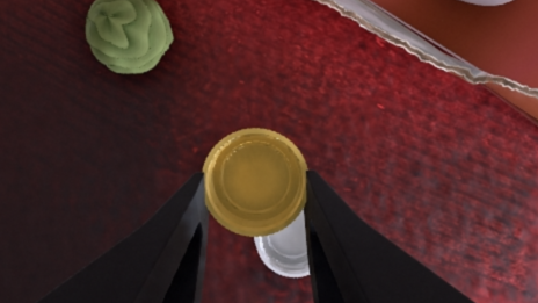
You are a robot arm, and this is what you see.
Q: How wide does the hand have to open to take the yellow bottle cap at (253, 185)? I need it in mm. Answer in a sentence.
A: The estimated width of the yellow bottle cap at (253, 185) is 30 millimeters.
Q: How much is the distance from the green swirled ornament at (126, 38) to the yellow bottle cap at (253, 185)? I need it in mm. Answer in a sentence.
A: The yellow bottle cap at (253, 185) lies at a distance from the green swirled ornament at (126, 38) of about 88 millimeters.
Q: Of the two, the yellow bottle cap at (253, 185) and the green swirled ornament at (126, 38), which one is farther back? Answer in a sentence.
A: Looking at the yellow bottle cap at (253, 185) and the green swirled ornament at (126, 38), the one further back is the green swirled ornament.
